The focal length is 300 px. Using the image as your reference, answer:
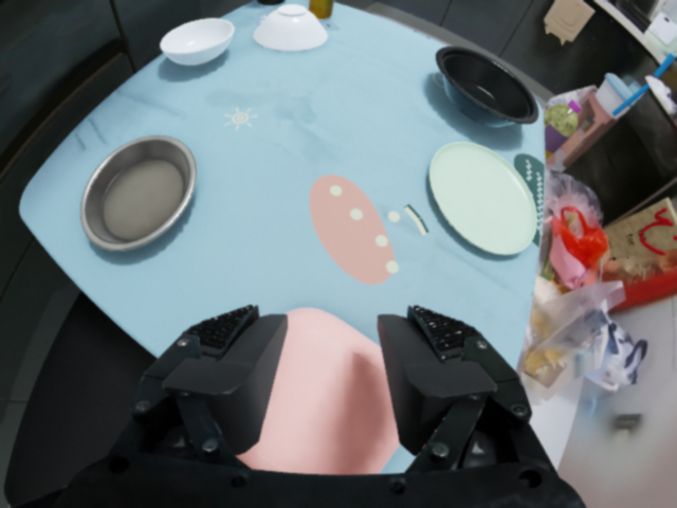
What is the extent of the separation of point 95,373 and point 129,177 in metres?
0.321

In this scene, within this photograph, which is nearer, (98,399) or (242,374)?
(242,374)

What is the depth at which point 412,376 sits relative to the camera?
0.280ft

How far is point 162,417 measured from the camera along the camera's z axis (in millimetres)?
69

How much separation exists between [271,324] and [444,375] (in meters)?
0.085

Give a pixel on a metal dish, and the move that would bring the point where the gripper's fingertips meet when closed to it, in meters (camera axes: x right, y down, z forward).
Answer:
(150, 197), offset (-0.168, -0.087, 0.072)

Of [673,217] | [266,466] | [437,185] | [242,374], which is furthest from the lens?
[673,217]

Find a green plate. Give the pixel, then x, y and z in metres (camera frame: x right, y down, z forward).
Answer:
(502, 213), at (0.175, -0.043, 0.287)

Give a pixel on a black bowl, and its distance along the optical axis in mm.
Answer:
(461, 69), 362 mm

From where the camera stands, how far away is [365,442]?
0.551ft

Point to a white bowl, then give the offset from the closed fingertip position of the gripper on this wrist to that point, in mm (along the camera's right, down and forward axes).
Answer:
(190,46), offset (-202, -325, 151)

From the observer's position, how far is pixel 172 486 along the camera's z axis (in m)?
0.032

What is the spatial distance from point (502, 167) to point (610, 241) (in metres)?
0.935

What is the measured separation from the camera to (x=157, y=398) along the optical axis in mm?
70

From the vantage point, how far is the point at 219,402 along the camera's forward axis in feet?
0.248

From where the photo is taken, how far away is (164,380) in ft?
0.255

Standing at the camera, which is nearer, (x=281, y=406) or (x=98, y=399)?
(x=281, y=406)

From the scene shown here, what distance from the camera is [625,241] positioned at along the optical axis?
71.6 centimetres

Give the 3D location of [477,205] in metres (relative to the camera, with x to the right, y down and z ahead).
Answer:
(0.142, -0.049, 0.284)

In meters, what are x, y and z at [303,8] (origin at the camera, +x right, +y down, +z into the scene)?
(-0.050, -0.343, 0.324)

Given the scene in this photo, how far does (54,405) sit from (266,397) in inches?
20.19
